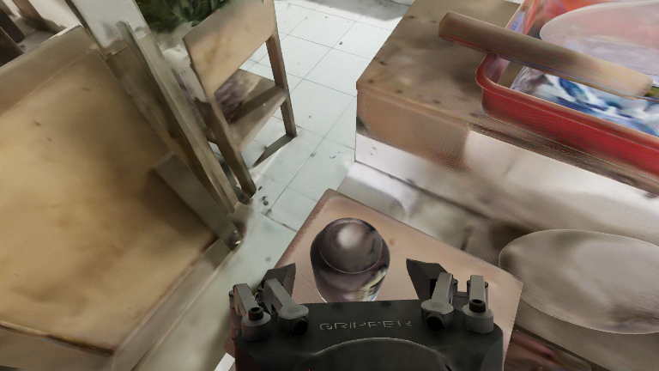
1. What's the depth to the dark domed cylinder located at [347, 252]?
7.4 inches
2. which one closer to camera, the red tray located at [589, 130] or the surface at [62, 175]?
the red tray located at [589, 130]
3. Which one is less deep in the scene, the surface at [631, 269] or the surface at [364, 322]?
the surface at [364, 322]
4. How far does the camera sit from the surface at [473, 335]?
4.2 inches
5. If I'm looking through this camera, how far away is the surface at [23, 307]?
31.9 inches
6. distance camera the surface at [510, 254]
15.7 inches
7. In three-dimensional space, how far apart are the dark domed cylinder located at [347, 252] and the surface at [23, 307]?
40.6 inches
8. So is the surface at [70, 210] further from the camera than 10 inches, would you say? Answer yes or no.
yes
